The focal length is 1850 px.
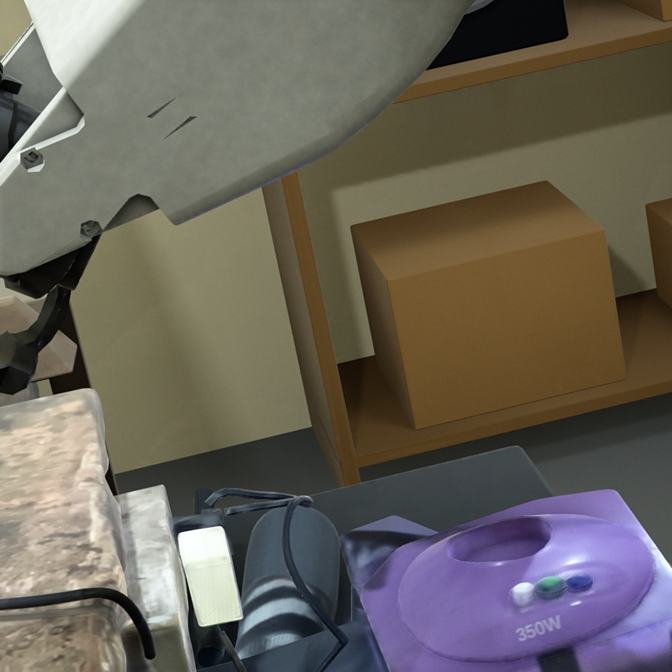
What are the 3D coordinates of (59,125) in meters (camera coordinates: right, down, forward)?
(-0.086, -0.066, 0.578)

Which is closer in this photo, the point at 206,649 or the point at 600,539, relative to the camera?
the point at 600,539

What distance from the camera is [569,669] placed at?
93.3 centimetres

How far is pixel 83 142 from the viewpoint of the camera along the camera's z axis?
1.892 ft

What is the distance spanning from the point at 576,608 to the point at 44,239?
45.5 cm

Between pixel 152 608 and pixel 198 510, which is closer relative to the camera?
pixel 152 608

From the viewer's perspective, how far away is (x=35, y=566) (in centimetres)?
79.8

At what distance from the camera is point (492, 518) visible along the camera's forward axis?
3.530 ft

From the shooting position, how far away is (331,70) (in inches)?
23.15

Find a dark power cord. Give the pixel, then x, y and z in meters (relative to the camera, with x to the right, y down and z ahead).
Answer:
(64, 596), at (-0.109, 0.105, 0.744)

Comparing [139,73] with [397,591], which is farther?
[397,591]

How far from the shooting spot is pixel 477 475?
1.46m

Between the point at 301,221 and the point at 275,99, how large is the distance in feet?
6.13

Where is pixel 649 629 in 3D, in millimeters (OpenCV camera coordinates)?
(158, 148, 932)

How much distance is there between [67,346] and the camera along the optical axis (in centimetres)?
109.4

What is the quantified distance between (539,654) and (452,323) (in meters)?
1.65

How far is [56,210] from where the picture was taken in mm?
584

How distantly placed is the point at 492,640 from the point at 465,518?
0.45m
